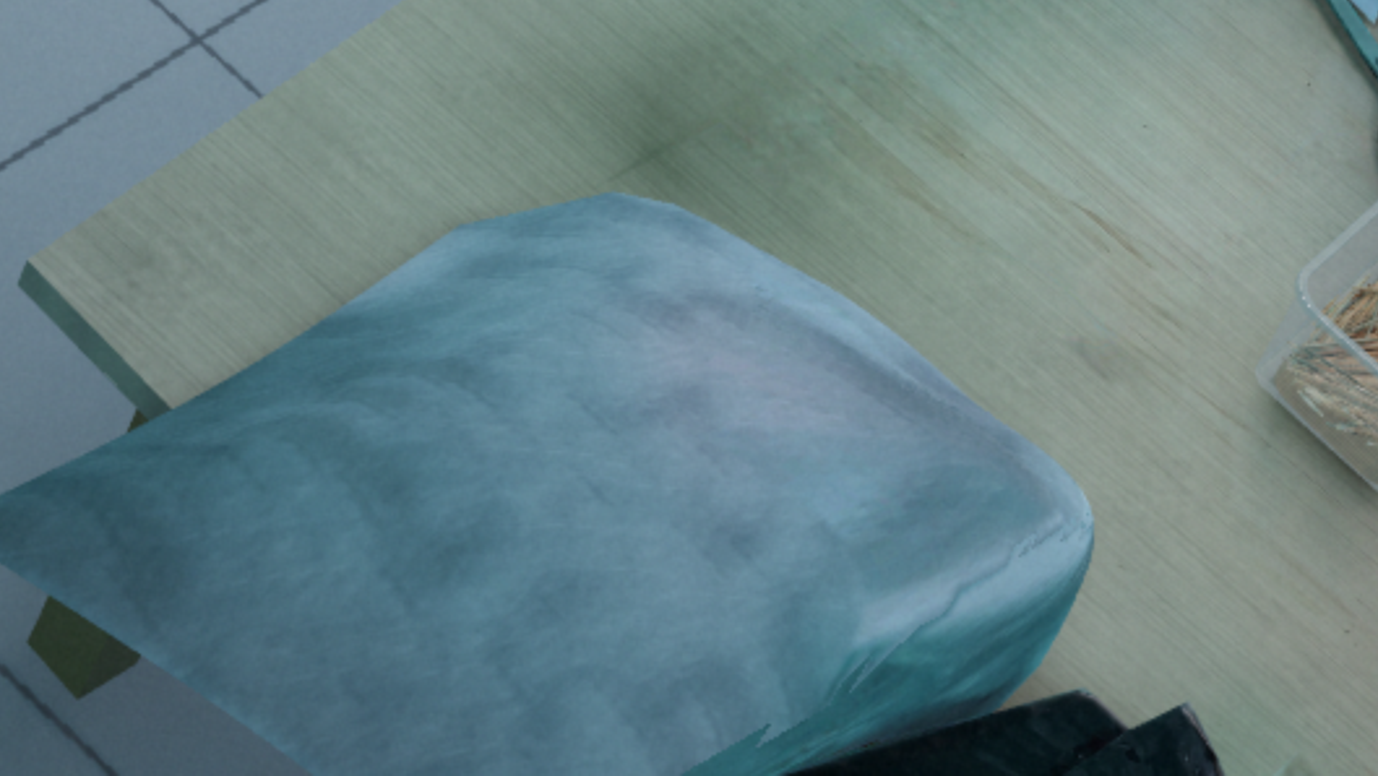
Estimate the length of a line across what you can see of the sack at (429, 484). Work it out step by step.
Real size ≈ 45.5 cm
Endpoints: (18, 484), (1077, 484)
Apparent size = 1077 - 18 = 1059 px
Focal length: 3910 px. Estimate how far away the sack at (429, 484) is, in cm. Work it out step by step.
Distance from the camera = focal length · real size / apparent size = 3910 · 45.5 / 1059 = 168.0 cm
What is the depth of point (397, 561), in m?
1.608
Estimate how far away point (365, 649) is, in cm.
161.0
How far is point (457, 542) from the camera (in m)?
1.607
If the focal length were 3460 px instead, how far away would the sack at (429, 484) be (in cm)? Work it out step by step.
Distance from the camera = focal length · real size / apparent size = 3460 · 45.5 / 1059 = 148.7 cm
